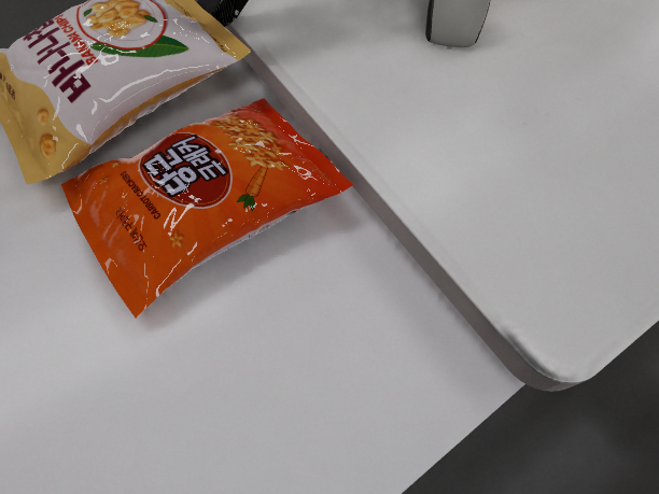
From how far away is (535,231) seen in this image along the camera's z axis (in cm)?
36.5

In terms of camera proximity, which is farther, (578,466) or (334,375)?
(578,466)

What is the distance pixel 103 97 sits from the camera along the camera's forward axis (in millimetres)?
369

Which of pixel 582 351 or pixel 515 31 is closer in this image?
pixel 582 351

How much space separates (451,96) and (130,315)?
0.386m

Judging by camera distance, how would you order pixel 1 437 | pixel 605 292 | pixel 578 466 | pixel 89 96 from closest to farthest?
pixel 1 437, pixel 605 292, pixel 89 96, pixel 578 466

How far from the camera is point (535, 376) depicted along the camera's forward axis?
0.982ft

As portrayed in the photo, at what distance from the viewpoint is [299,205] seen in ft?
1.194

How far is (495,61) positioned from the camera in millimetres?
496

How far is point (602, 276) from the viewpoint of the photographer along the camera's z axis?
34.7 cm

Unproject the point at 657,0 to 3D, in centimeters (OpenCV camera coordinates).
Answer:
(47.4, -35.5, 61.9)

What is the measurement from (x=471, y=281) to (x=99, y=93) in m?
0.357

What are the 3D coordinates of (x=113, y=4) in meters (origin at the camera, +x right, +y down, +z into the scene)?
(-0.208, -0.232, 0.408)

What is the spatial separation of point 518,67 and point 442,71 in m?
0.097

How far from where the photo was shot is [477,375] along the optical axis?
1.094 feet

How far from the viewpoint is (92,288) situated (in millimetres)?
339

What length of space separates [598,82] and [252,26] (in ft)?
1.337
